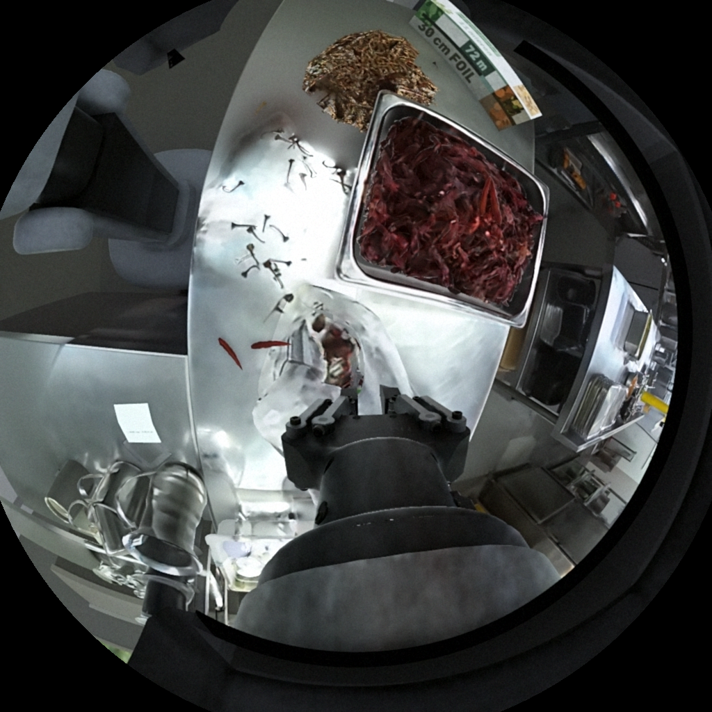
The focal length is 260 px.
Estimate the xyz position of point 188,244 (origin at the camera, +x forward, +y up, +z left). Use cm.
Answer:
(73.5, 38.7, 58.0)

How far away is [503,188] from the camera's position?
31.6 cm

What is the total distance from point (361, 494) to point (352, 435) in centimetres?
5.7

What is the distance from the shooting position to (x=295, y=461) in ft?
0.367

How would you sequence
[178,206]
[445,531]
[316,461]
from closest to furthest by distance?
[445,531] → [316,461] → [178,206]

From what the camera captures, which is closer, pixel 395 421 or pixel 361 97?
pixel 395 421

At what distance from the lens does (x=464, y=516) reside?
0.040 meters

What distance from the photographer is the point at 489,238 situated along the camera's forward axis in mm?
289

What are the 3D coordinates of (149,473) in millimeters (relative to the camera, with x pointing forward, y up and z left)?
(332, -205, 361)

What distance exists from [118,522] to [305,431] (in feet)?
1.661

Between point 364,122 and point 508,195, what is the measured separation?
253mm

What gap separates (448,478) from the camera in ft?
0.356

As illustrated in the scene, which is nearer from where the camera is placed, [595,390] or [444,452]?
[444,452]

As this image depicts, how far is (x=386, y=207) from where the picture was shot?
0.286 meters

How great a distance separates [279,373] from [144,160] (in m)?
0.537

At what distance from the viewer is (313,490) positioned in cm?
37.2

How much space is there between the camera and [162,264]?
0.729 m
